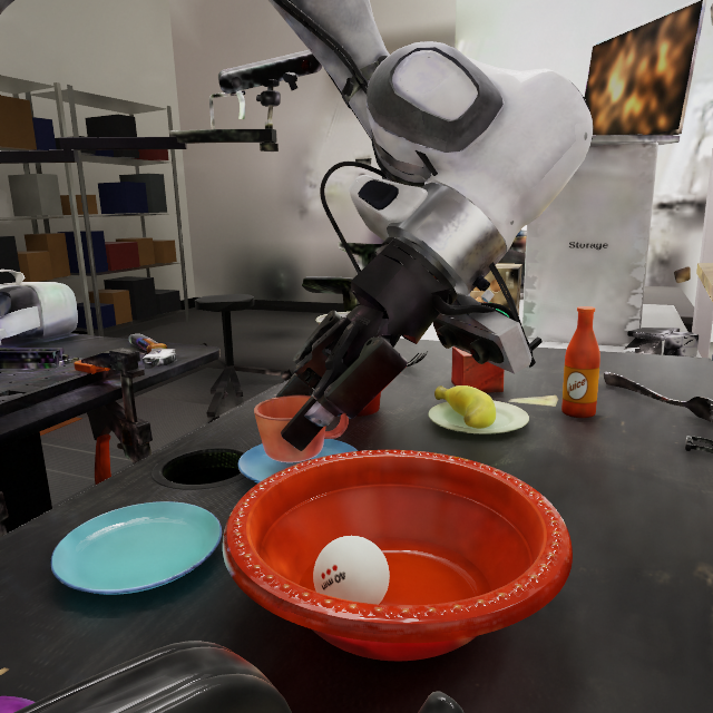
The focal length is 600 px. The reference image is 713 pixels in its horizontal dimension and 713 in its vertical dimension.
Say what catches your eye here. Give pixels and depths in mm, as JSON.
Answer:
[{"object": "red bowl", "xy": [449, 552], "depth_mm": 363}, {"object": "turquoise plate", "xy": [178, 546], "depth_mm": 380}, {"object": "laptop", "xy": [657, 58], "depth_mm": 1277}, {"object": "bar clamp", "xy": [128, 431], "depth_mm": 702}, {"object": "red-orange bottle", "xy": [574, 398], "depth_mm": 593}]

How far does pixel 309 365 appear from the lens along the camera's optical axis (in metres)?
0.504

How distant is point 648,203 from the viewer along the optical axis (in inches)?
48.49

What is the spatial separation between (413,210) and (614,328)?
1005 mm

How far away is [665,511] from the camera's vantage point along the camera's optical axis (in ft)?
1.359

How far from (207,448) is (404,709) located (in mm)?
333

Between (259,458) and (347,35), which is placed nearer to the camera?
(259,458)

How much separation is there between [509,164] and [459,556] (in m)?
0.282

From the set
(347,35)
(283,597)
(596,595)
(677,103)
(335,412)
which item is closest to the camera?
(283,597)

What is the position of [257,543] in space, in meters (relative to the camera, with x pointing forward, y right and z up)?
(0.315, -0.052, -0.098)

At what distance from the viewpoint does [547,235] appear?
4.354 ft

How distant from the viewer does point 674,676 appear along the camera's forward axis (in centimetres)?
27.1

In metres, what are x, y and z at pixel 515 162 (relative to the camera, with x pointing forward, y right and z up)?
(0.446, 0.118, 0.145)

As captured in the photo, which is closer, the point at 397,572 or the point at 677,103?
the point at 397,572

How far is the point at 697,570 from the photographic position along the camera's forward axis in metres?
0.348

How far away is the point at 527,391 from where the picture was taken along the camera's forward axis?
68.5 centimetres

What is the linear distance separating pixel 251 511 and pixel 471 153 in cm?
31.0

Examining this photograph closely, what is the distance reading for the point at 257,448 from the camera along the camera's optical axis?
51.3 centimetres
